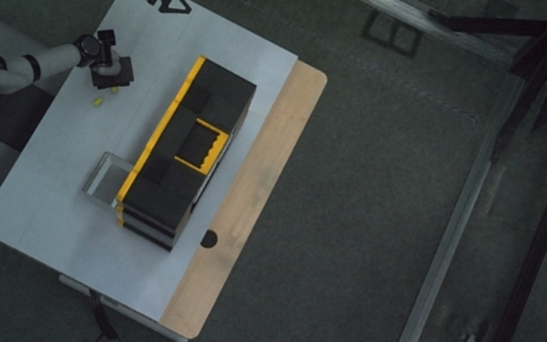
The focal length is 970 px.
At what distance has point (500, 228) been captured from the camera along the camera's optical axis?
324.8cm

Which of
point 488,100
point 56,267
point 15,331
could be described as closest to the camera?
point 56,267

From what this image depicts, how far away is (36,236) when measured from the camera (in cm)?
239.4

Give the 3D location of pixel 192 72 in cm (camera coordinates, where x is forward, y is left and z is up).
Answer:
(222.9, 18.6, 22.7)

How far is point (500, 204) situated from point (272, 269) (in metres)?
0.813

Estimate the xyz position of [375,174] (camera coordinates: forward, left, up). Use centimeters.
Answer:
(323.4, -33.9, -1.2)

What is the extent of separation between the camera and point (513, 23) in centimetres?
318.1

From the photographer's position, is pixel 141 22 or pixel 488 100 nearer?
pixel 141 22

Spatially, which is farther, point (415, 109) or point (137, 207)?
point (415, 109)

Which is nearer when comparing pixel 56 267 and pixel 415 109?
pixel 56 267

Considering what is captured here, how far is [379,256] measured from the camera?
3.162m

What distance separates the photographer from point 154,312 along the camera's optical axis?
238.8 centimetres

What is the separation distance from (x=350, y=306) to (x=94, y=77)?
1.196 m

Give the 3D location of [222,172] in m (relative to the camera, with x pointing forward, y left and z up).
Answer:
(2.505, 0.132, -0.003)

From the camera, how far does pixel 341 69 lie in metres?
3.316

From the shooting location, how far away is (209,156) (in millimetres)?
2185

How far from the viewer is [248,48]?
8.547 feet

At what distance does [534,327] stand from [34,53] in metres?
1.892

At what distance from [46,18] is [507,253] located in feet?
5.633

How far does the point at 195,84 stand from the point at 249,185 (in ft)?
1.307

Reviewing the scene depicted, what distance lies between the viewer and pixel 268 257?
311.0 cm

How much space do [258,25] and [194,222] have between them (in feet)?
3.503

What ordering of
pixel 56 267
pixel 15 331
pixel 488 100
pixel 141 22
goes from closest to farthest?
pixel 56 267 → pixel 141 22 → pixel 15 331 → pixel 488 100
